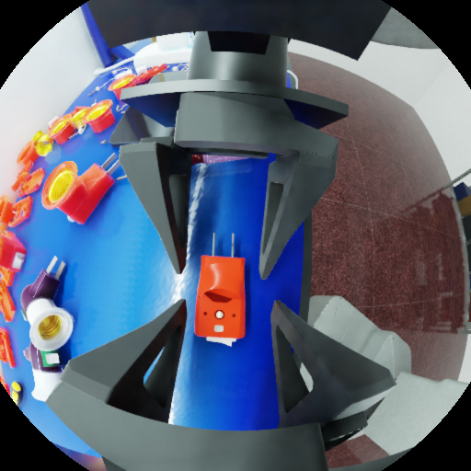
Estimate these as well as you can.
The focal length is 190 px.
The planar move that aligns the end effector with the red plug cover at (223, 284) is 4 mm left and 13 mm up.
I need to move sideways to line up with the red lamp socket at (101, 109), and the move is 166 mm left.
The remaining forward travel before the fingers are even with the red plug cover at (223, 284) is 7 mm.
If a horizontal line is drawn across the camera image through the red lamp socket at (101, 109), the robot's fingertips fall below it.
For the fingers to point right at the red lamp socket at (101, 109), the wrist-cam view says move up.
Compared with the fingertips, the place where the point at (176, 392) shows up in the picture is lower.
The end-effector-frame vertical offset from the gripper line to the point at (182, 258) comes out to 24 mm up.
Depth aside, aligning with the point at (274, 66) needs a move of 22 mm right and 129 mm up.
